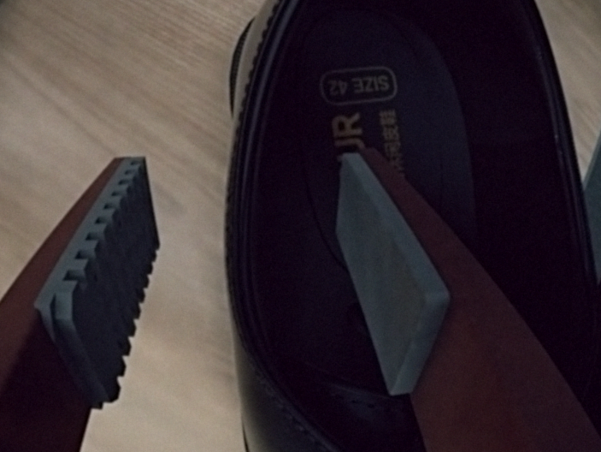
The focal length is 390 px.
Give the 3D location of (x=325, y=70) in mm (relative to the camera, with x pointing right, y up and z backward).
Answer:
(8, 46, -110)

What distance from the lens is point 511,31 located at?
7.4 centimetres

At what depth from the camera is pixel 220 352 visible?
152 millimetres

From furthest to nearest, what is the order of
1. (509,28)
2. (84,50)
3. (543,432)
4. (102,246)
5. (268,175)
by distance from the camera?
(84,50) > (268,175) > (509,28) > (102,246) > (543,432)

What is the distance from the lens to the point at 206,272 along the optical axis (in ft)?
0.488

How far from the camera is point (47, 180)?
13.6 cm

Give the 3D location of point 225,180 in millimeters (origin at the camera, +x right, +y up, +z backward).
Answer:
(-29, 18, -147)

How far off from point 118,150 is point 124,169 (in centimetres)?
9.1

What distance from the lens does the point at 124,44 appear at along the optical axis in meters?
0.137

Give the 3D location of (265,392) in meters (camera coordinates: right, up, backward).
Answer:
(-0.005, -0.028, -0.061)

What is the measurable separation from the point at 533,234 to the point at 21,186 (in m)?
0.188

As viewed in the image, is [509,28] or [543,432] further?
[509,28]

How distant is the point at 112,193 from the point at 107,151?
10.1 centimetres

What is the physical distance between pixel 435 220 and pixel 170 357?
5.25 inches

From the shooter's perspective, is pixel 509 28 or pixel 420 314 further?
pixel 509 28

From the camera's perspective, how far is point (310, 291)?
119mm

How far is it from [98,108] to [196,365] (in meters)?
0.114

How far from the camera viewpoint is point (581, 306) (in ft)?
0.232

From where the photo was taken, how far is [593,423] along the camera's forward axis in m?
0.781

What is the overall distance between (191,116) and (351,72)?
0.066 meters

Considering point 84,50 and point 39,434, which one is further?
point 84,50

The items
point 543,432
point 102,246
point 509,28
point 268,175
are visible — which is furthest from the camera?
point 268,175

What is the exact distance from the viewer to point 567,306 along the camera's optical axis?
3.19 inches
